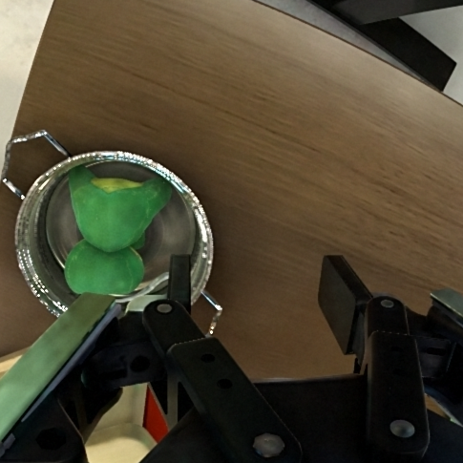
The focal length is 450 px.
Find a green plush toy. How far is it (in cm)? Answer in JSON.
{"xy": [107, 221], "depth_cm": 20.5}
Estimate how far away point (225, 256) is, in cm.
24.8
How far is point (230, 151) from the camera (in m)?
0.230
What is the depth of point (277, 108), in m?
0.223
